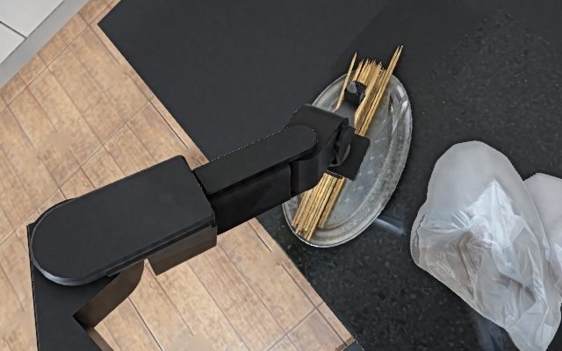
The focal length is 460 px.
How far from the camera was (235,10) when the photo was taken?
3.111 ft

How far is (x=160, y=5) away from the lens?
100.8cm

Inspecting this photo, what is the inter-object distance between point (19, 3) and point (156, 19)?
1.47 meters

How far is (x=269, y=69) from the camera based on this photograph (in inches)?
35.24

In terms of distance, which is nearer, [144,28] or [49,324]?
[49,324]

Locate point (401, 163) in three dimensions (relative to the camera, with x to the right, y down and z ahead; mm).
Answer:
(202, -20, 761)

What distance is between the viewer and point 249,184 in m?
0.50

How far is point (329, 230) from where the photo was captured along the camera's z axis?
0.78 m

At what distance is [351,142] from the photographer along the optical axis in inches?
26.09

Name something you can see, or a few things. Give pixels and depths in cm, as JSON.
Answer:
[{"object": "white plastic bag", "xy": [486, 205], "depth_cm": 63.9}]

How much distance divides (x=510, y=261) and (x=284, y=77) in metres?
0.51

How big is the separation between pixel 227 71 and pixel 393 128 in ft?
1.16

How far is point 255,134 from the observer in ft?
2.87

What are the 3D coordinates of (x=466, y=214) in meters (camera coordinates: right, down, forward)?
(0.260, 0.055, 0.639)

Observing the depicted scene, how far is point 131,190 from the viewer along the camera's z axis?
1.480ft

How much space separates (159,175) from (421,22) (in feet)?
1.95

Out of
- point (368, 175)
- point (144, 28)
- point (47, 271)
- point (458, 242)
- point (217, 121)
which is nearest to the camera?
point (47, 271)

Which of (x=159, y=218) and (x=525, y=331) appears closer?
(x=159, y=218)
